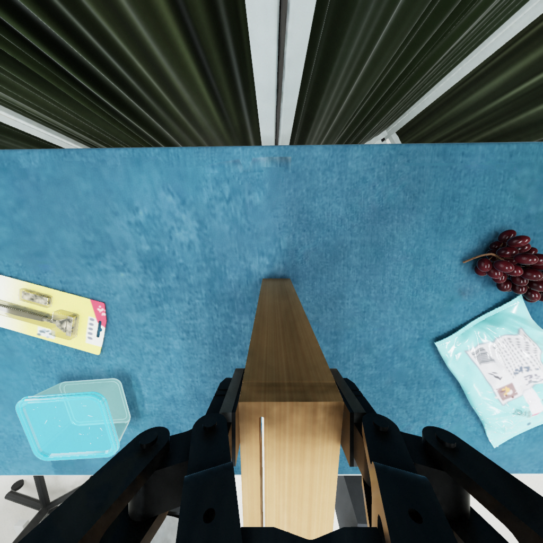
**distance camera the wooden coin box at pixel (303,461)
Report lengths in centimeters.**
Around 8.7 cm

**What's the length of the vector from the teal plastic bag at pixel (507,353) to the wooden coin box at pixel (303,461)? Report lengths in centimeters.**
Around 42.3 cm

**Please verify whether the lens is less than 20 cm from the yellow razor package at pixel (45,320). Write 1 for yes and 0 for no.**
0

